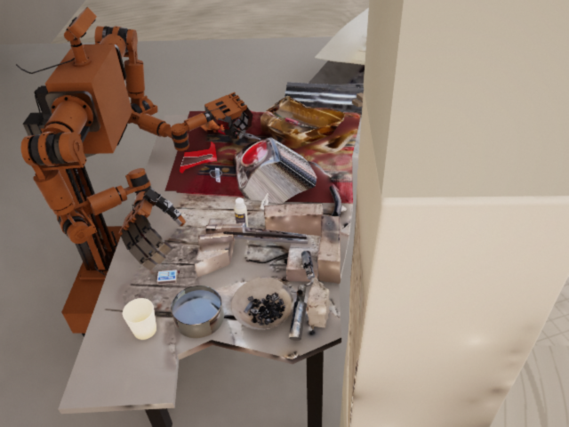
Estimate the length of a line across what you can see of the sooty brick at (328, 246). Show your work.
Real span ≈ 24.2 cm
Edge pixels: (328, 216), (328, 281)
Span in the image = 281 - 216 = 65 px
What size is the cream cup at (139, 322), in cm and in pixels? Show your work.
Real span ≈ 13.1 cm
Edge pixels: (136, 299), (142, 339)
Span in the image = sqrt((142 - 136)^2 + (339 - 299)^2) = 40 px
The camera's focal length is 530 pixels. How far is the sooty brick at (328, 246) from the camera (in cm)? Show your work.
Depth = focal length * real span / span in the image = 530 * 24.2 / 65 = 197.3 cm
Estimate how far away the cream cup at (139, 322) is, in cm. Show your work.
Depth = focal length * real span / span in the image = 530 * 13.1 / 40 = 173.6 cm
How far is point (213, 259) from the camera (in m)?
1.87
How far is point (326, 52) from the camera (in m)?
3.95
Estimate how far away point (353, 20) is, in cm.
396.7
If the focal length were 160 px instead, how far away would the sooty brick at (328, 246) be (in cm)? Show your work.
Depth = focal length * real span / span in the image = 160 * 24.2 / 65 = 59.6 cm
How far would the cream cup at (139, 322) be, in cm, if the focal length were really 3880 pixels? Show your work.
Depth = focal length * real span / span in the image = 3880 * 13.1 / 40 = 1270.7 cm
